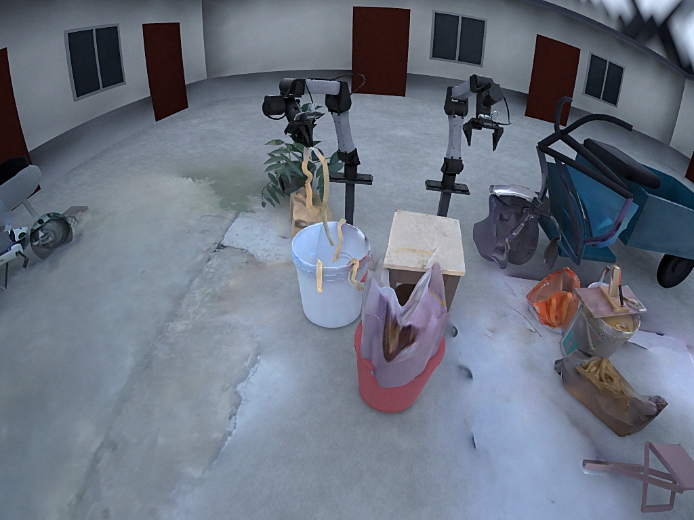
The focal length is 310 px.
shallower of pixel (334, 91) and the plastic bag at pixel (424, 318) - the plastic bag at pixel (424, 318)
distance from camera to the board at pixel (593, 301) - 38 in
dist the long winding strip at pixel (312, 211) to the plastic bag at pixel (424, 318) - 24 in
